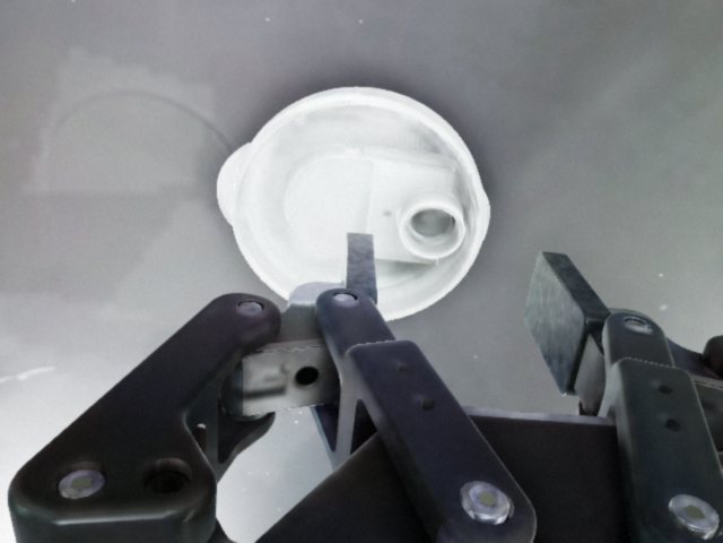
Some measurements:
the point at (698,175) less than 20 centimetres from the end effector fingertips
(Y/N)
Y
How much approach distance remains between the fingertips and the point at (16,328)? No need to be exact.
7 centimetres
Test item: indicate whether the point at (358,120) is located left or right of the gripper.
left
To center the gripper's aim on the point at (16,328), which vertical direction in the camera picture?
down
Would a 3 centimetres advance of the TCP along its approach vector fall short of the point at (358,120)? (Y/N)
Y
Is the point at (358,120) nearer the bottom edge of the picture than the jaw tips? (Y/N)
N
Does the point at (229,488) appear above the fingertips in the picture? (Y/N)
N
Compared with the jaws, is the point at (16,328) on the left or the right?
left
